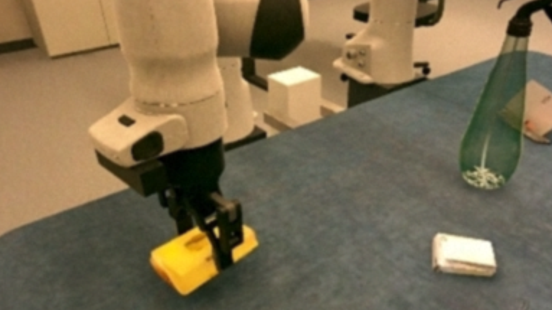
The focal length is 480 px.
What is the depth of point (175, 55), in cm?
40.9
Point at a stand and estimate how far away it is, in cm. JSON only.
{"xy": [546, 111], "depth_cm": 92.8}
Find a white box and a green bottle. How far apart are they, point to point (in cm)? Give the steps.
White box: at (453, 261), depth: about 61.6 cm
Green bottle: at (489, 127), depth: about 72.1 cm
Offset across the image: about 20.7 cm
Depth offset = 72.1 - 61.6 = 10.5 cm
Total distance = sqrt(offset across the image^2 + depth offset^2) = sqrt(20.7^2 + 10.5^2) = 23.2 cm
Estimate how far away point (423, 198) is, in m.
0.77
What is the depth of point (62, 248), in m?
0.67
